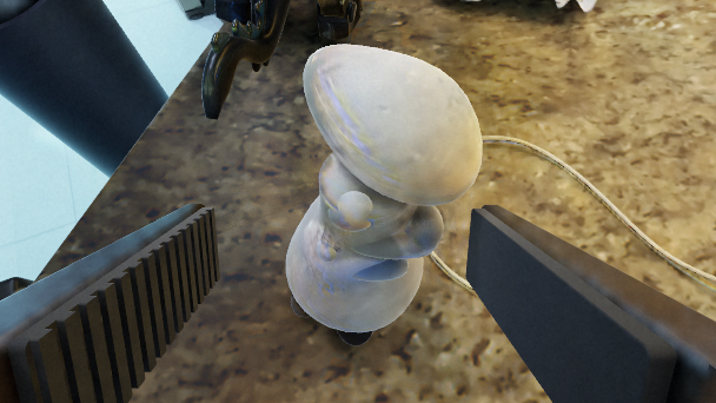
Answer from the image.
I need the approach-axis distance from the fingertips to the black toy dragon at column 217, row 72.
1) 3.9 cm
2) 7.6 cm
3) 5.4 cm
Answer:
2
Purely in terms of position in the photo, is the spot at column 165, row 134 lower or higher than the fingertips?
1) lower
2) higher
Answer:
2
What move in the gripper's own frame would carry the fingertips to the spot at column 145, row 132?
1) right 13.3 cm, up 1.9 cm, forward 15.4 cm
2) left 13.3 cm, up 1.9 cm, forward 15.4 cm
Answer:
2
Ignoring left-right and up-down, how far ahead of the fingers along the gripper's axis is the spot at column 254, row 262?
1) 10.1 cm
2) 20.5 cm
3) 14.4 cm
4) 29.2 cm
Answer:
1
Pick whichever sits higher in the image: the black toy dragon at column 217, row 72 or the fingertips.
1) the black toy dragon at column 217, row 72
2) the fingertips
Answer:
1
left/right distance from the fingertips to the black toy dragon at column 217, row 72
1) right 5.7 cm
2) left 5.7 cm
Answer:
2
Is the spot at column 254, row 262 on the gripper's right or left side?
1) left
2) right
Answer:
1
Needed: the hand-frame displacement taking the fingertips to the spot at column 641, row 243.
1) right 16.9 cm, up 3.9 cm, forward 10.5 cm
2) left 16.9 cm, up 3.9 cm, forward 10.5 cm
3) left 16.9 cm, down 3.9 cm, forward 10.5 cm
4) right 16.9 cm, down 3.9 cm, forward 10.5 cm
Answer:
4
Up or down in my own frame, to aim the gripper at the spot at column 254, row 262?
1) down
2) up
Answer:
1
